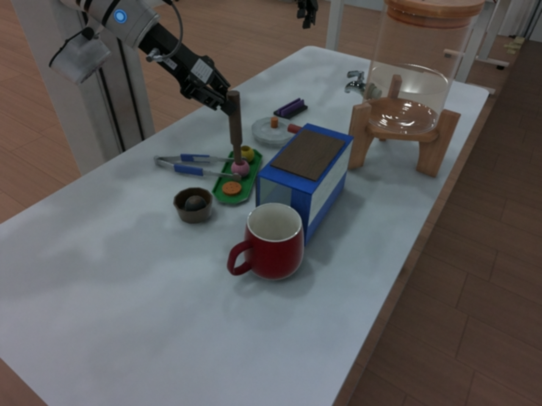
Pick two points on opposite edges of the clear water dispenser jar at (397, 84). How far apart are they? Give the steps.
Real size ~ 19.3 cm
Endpoints: (381, 128), (423, 16)
Size in pixels = sqrt((423 - 381)**2 + (128 - 16)**2) = 120 px
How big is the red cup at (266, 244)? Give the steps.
Real size ~ 11.2 cm
Endpoints: (262, 278), (271, 203)
Size in pixels = sqrt((271 - 262)**2 + (278 - 203)**2) = 76 px
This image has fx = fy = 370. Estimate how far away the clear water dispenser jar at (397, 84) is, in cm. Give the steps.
Depth = focal length * real size / size in pixels = 370 * 19.3 / 120 = 59.5 cm
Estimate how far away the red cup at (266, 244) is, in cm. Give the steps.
Depth = focal length * real size / size in pixels = 370 * 11.2 / 76 = 54.5 cm
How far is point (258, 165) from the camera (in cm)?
76.1
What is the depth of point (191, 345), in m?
0.484
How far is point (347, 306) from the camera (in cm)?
53.2
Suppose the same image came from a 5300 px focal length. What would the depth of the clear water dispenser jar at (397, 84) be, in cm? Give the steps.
Depth = focal length * real size / size in pixels = 5300 * 19.3 / 120 = 852.4 cm
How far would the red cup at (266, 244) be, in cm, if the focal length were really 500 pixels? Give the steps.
Depth = focal length * real size / size in pixels = 500 * 11.2 / 76 = 73.7 cm
